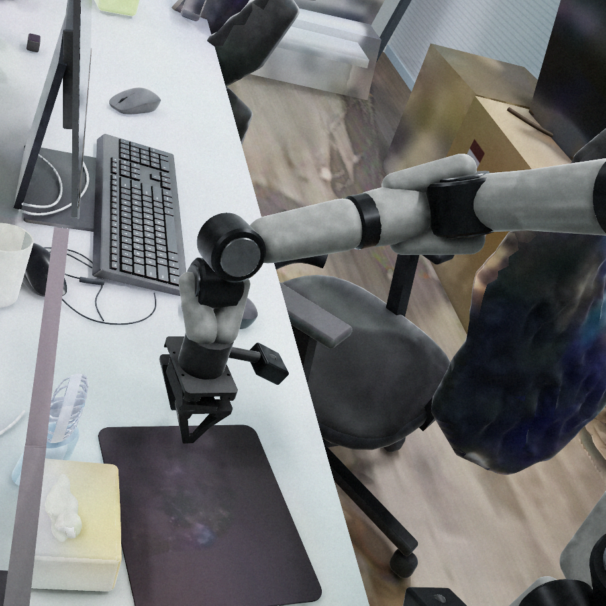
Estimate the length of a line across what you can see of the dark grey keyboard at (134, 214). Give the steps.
Actual size ≈ 14.9 cm
Opposite edges: (94, 213), (180, 216)
Size in pixels = √((180 − 94)² + (216 − 213)²) = 86 px
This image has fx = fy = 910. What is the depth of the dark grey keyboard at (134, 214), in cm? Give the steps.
Distance from the camera = focal length × actual size / size in pixels = 910 × 14.9 / 86 = 157.7 cm
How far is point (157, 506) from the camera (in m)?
1.026
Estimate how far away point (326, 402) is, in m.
1.753
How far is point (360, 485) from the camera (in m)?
2.105
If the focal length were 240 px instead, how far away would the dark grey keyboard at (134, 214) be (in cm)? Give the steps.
Distance from the camera = focal length × actual size / size in pixels = 240 × 14.9 / 86 = 41.6 cm
